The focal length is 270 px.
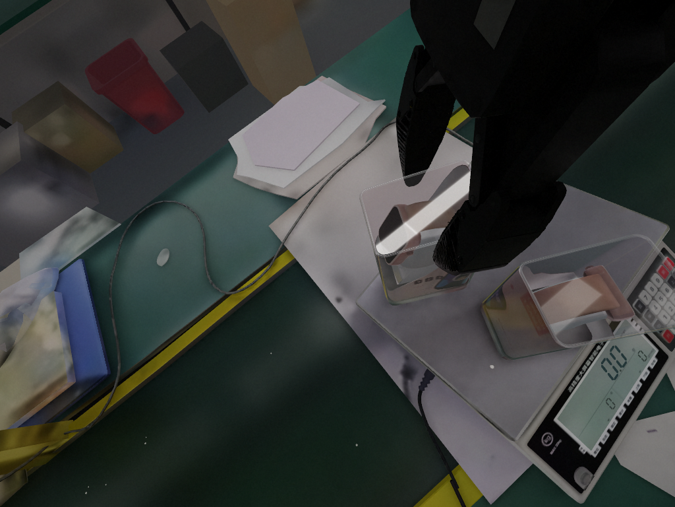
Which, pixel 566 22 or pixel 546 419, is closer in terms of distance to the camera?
pixel 566 22

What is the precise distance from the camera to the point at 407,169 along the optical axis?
21.1cm

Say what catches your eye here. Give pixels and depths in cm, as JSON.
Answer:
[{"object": "black power cord", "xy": [427, 379], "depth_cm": 36.3}, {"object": "dark grey cord", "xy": [118, 360], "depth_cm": 52.6}]

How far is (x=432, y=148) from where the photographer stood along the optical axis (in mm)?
197

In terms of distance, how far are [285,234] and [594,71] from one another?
51.0 cm

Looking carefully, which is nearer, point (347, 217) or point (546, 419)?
point (546, 419)

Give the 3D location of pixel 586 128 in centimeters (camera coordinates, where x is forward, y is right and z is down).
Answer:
(8.1, 7.4, -3.7)

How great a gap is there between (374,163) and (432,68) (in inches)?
17.16

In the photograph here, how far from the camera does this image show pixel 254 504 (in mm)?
400

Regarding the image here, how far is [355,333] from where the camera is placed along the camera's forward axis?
461 mm

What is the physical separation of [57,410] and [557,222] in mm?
880

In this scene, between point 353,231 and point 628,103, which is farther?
point 353,231

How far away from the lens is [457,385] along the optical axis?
294 mm

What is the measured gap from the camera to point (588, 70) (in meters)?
0.069

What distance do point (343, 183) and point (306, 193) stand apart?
0.081 meters

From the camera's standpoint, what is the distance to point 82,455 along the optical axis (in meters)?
0.493

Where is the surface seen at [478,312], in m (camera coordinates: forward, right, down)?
(0.317, 0.164, 0.069)

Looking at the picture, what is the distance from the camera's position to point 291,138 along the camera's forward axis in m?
0.642
